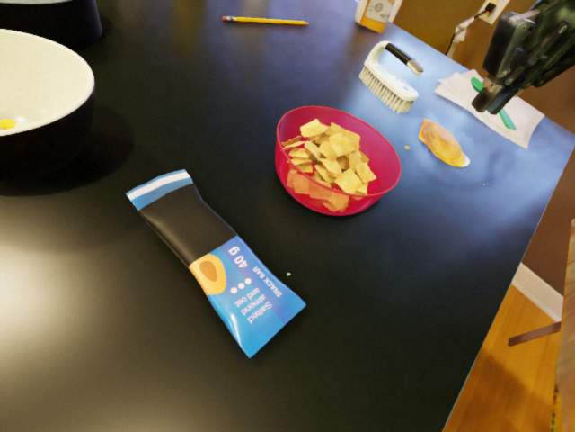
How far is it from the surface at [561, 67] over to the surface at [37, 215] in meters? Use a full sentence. Between the surface at [561, 67] and the surface at [37, 215], the distance is 0.546 m.
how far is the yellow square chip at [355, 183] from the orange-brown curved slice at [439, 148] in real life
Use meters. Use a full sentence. The 3D distance between the orange-brown curved slice at [439, 148] and the yellow square chip at [355, 183] comes to 0.197 m.
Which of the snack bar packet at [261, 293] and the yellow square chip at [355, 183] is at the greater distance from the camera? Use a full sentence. Comparing how far the snack bar packet at [261, 293] and the yellow square chip at [355, 183] are from the camera, the farther is the yellow square chip.
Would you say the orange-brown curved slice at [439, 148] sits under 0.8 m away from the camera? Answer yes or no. Yes.
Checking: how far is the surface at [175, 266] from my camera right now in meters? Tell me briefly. The depth of the surface at [175, 266] is 0.189 m.
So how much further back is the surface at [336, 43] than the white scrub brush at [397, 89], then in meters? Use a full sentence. Compared with the white scrub brush at [397, 89], the surface at [336, 43] is farther from the lens by 0.126 m.
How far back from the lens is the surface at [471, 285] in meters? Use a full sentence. The surface at [471, 285] lies at roughly 0.250 m from the camera.
